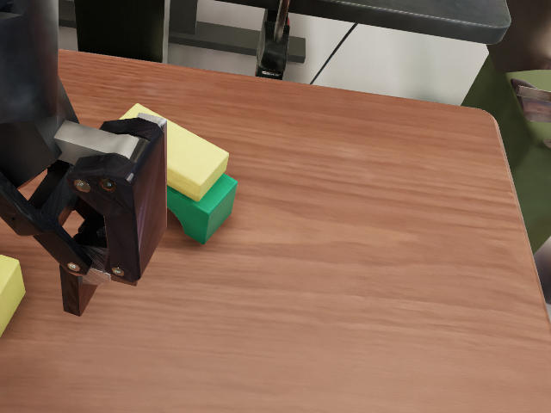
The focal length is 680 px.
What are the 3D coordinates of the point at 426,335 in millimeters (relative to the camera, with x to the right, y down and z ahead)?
(82, 70, 371)

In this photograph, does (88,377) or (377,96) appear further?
(377,96)

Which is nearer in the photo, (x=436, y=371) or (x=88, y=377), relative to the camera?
(x=88, y=377)

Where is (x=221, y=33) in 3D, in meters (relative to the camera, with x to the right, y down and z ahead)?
(-0.127, -0.410, 1.606)

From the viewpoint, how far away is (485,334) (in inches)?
14.88

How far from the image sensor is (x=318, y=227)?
15.83 inches

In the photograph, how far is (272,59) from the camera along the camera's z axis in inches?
19.87

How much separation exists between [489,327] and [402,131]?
0.491ft

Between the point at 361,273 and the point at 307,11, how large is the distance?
8.65 inches

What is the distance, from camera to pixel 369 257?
0.396 meters

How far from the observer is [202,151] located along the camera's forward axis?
361 millimetres

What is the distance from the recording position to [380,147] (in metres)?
0.452

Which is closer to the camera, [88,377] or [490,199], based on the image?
[88,377]

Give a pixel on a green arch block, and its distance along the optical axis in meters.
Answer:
(194, 224), 0.369 meters

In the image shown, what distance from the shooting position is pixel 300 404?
0.334 meters

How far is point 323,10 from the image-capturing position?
19.90 inches

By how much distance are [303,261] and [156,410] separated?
117 millimetres

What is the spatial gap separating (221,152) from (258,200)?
53 mm
